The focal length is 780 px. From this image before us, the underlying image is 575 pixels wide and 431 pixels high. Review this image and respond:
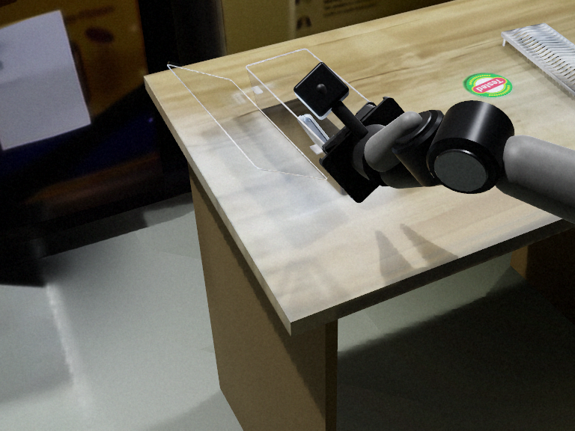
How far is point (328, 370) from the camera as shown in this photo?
3.332ft

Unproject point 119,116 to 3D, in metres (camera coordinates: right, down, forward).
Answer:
(-0.411, -0.243, 1.905)

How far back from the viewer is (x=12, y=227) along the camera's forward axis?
1979 millimetres

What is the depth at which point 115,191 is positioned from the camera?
6.676 feet

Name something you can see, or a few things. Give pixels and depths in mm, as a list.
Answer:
- slotted tray insert [550, 43]: 1288 mm

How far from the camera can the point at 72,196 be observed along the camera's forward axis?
1989 millimetres

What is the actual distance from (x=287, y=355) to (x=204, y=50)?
49.76 inches

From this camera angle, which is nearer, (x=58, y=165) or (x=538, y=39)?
(x=538, y=39)

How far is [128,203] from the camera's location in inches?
86.69

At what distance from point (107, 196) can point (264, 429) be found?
2.783 feet

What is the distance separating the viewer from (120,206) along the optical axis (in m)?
2.197

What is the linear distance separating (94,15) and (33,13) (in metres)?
0.132

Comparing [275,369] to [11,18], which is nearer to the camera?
[275,369]

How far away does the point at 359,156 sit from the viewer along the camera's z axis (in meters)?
0.781

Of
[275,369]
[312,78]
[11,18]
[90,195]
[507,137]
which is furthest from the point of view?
[90,195]

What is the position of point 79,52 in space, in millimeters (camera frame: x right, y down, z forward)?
(-471, -369, 1766)

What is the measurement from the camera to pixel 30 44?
170.6 centimetres

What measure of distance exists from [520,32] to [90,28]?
94.7 cm
